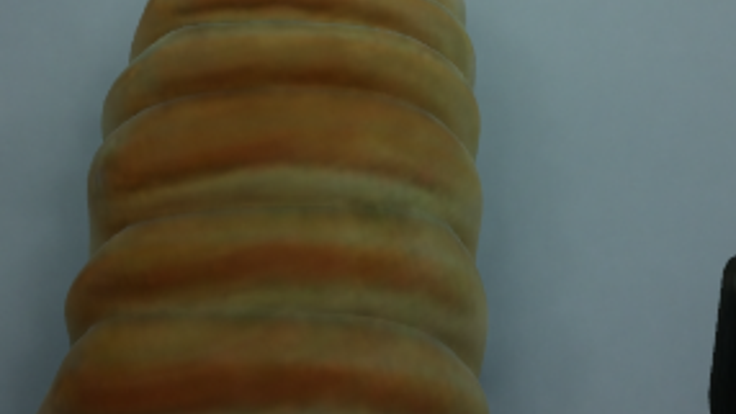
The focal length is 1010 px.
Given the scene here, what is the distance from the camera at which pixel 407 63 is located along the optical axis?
16.3 centimetres

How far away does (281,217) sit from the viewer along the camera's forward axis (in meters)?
0.143

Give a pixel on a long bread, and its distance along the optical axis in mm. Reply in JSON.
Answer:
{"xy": [320, 147], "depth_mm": 149}

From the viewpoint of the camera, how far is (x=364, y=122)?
152 mm

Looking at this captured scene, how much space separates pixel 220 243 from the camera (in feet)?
0.454

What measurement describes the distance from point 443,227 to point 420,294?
1.5 centimetres

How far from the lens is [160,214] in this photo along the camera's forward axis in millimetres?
148

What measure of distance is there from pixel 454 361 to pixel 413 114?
0.041 m

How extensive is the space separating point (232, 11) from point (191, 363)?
6.6cm

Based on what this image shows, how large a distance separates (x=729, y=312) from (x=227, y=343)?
0.202 feet

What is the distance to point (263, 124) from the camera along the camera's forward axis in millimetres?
150

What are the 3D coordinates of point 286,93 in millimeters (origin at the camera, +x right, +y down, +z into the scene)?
(-13, -18, 156)

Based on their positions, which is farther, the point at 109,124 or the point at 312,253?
the point at 109,124

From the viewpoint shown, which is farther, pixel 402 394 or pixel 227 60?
pixel 227 60

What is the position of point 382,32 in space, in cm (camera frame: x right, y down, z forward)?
(0.2, -2.9, 16.6)

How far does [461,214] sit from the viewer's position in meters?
0.160

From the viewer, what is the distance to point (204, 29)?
0.164 meters
